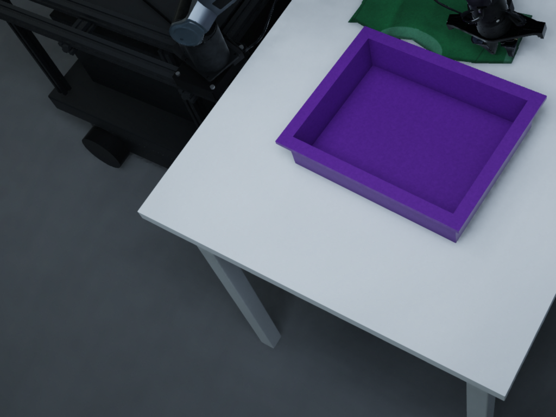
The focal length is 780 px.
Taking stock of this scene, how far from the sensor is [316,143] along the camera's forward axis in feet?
4.55

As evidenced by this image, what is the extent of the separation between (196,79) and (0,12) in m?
0.57

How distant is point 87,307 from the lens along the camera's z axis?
2.20m

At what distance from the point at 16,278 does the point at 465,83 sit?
1529mm

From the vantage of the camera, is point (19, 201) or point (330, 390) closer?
point (330, 390)

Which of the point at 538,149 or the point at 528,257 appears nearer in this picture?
the point at 528,257

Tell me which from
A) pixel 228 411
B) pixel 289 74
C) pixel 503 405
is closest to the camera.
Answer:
pixel 289 74

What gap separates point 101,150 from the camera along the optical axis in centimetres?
234.2

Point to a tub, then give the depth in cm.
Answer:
[430,115], 136.4 cm

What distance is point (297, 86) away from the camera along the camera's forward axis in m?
1.47

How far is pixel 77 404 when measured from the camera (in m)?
2.06

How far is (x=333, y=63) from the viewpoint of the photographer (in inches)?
57.99

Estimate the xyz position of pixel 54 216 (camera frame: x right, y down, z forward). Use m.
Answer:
(-0.686, 0.026, 2.379)

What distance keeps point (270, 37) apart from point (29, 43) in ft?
2.79

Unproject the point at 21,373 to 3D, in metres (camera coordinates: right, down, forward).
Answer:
(-0.707, 0.456, 2.140)

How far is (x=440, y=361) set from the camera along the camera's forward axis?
115.5cm

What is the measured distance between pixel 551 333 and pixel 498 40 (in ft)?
2.91

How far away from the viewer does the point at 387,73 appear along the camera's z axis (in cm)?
142.9
